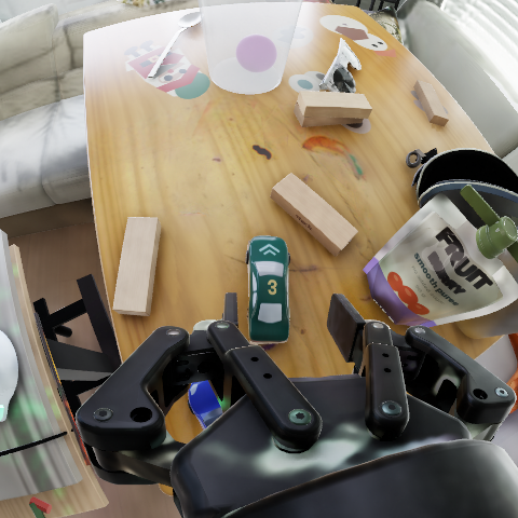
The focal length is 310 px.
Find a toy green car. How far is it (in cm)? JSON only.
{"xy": [272, 272], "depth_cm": 19.8}
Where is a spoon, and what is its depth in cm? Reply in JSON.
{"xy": [195, 19], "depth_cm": 38.3}
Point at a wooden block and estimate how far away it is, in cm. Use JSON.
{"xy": [319, 122], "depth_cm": 28.8}
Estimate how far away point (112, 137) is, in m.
0.293
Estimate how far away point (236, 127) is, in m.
0.292
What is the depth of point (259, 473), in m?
0.058
